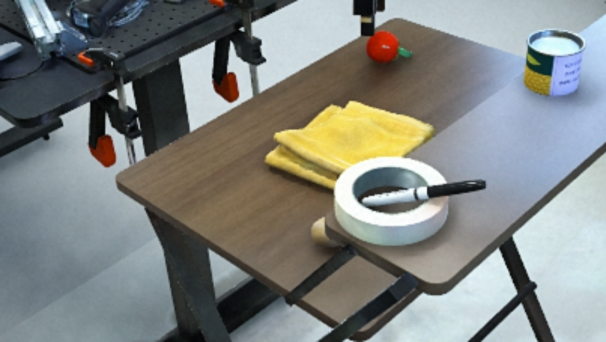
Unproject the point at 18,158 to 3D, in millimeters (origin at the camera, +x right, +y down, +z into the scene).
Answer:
(-842, -35, 2502)

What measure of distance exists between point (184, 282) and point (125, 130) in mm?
267

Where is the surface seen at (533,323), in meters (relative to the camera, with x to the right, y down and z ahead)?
(0.424, 0.280, 1.632)

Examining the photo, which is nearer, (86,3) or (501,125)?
(501,125)

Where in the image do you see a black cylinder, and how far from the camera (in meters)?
[84, 15], 1.340 meters

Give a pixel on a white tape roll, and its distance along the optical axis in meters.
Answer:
(427, 216), 0.828 meters

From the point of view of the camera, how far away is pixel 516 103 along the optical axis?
1030 mm

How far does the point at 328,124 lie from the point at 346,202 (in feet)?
1.259

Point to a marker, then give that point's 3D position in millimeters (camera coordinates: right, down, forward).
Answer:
(373,201), at (71, 30, 871)

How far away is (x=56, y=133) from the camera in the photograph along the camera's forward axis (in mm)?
2604

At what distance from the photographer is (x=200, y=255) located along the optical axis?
5.501ft

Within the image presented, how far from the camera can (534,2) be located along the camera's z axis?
312.1 cm

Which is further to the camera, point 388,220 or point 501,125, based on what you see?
point 501,125

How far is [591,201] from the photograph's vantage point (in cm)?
219.7

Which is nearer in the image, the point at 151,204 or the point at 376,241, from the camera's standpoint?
the point at 376,241

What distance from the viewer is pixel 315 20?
312.0 centimetres

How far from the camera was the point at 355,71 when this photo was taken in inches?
54.21

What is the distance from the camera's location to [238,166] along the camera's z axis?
1.179m

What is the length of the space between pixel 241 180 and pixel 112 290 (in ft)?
3.235

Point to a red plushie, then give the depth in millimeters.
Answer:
[385, 44], 1362 millimeters

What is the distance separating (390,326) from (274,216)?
2.886 feet
